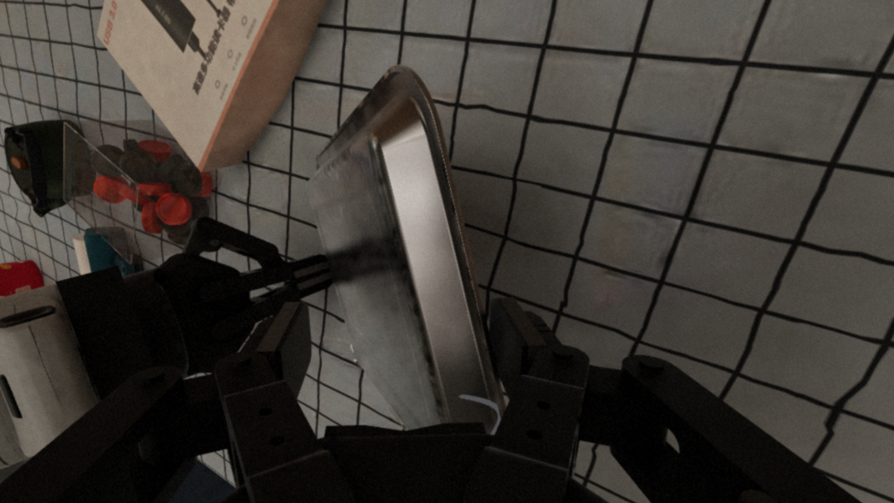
Taken left-right from the claw, the surface at (729, 357) is located 0.181 meters right.
The horizontal offset in the image from the tool tip to the white cardboard box seen at (231, 33) is 0.112 meters left.
To point straight at the white cardboard box seen at (231, 33), the robot's hand shifts in its camera picture up.
